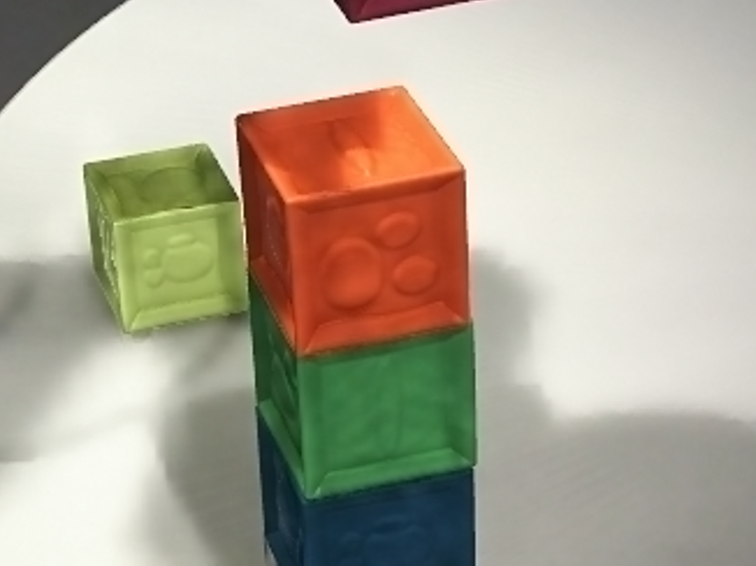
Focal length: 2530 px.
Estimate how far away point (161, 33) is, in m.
1.288
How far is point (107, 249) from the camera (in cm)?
104.8
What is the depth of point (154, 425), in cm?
98.5
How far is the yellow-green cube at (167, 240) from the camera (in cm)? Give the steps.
Real span ≈ 7.5 cm
Opposite edges: (152, 151), (181, 321)
Apparent span = √((181 − 152)² + (321 − 151)²) = 172 px
Depth = focal length × real span ÷ apparent span = 2530 × 7.5 ÷ 172 = 110.3 cm
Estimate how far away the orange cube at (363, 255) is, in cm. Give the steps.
Real span ≈ 7.4 cm
Opposite edges: (335, 97), (379, 342)
Apparent span = √((379 − 335)² + (342 − 97)²) = 249 px
Depth = focal length × real span ÷ apparent span = 2530 × 7.4 ÷ 249 = 75.2 cm
